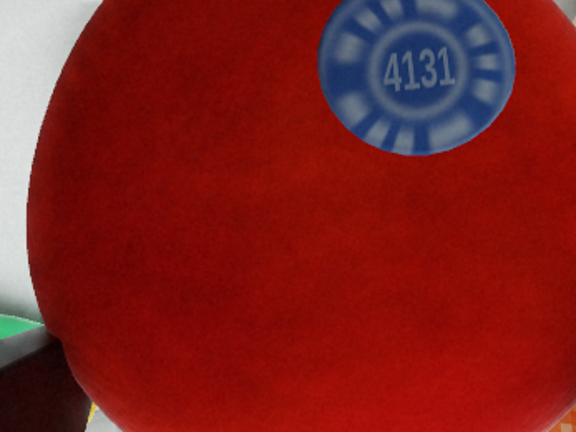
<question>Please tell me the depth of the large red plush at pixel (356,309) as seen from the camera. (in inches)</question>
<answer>4.7 in.</answer>
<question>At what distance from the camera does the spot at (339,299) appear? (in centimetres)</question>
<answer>11.9 cm.</answer>
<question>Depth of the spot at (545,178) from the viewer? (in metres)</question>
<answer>0.120 m.</answer>
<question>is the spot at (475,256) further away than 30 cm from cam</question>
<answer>No.</answer>
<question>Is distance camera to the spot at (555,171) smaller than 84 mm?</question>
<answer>No.</answer>
